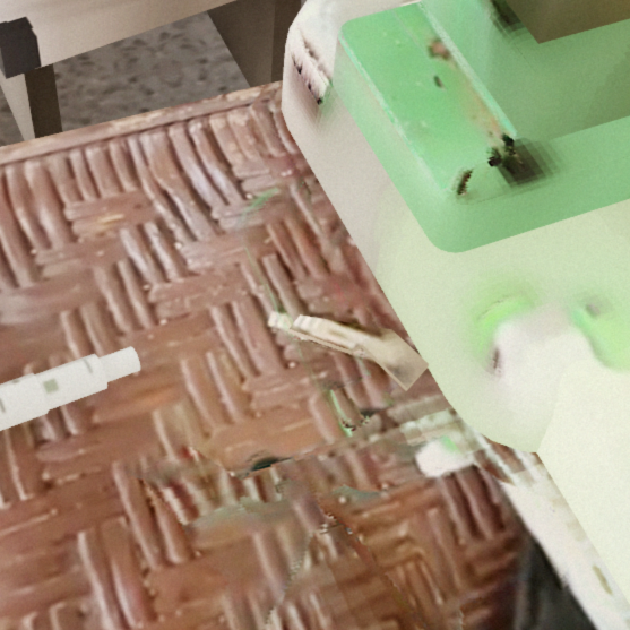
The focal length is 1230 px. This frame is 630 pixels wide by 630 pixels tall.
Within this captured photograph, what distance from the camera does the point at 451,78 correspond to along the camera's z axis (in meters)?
0.382

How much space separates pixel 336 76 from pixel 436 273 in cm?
7.5

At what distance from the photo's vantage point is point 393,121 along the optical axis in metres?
0.372

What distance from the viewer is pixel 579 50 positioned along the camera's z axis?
35.9 cm

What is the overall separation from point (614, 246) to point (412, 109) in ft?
0.243

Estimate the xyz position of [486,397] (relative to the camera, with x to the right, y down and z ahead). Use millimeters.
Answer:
(52, 25, 369)

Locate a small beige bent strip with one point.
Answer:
(403, 365)

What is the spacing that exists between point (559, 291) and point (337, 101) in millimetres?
103

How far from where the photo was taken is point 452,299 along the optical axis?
0.370m

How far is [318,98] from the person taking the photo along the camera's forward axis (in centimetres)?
42.1

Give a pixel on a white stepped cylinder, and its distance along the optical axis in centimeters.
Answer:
(14,403), 36.2 centimeters

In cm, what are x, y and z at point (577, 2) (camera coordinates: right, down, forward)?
(7.3, -8.7, 35.2)

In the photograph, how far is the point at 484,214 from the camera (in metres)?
0.358

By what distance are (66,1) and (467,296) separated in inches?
18.71

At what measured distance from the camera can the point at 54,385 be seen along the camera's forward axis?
0.368 m

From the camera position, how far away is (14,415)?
363 mm

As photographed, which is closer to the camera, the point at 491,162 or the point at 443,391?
the point at 491,162
